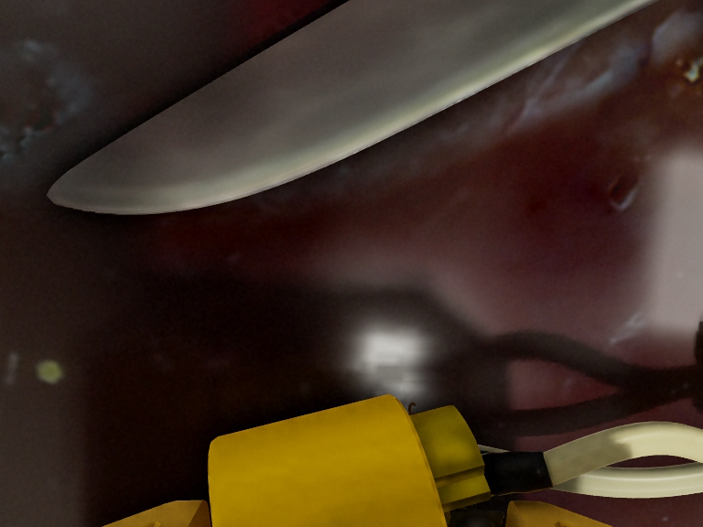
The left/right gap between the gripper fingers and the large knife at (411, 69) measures 0.007m to the right.
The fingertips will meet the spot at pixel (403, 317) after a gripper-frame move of 0.007m to the right, 0.019m up and 0.025m forward.
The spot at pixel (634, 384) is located 0.058m from the end effector's fingertips.
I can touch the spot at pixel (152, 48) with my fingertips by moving 0.031m to the left, 0.062m up and 0.033m forward.
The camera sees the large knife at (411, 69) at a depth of 0.084m.
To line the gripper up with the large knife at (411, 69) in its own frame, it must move 0.060m up.
